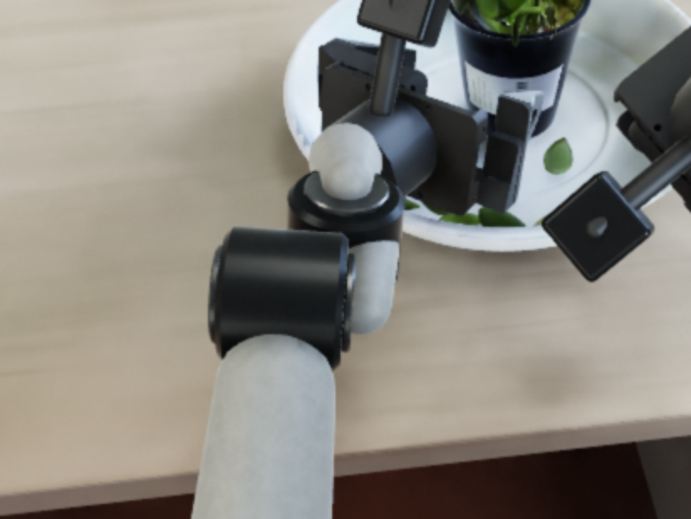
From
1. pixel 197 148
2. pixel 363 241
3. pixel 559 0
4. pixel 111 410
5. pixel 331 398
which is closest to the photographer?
pixel 331 398

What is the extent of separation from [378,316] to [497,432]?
0.505ft

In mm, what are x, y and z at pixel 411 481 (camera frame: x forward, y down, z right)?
(1399, 284, 85)

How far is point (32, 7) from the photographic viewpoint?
925mm

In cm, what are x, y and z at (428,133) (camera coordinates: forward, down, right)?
(61.1, -7.0, 4.6)

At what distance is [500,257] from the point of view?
0.70 meters

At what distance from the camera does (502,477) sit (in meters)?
1.39

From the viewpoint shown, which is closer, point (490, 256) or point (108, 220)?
point (490, 256)

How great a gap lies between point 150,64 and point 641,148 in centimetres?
42.4

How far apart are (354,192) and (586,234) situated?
0.401 feet

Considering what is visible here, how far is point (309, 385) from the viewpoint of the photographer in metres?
0.47

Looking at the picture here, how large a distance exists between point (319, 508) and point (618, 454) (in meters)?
1.02

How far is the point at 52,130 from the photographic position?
2.689 feet

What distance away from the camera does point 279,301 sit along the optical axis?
47.8 cm

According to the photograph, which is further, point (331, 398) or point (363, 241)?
point (363, 241)

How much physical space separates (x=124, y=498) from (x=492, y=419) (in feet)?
0.70

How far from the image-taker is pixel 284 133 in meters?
0.80

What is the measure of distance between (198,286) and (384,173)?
0.18m

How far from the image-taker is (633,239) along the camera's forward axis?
54.2 cm

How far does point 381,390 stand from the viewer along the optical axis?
0.64 metres

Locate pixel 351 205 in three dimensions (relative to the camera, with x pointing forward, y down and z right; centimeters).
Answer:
(52.4, -2.6, 0.3)

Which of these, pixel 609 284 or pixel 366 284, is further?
pixel 609 284

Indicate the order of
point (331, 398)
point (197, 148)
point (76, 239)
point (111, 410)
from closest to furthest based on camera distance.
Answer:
1. point (331, 398)
2. point (111, 410)
3. point (76, 239)
4. point (197, 148)
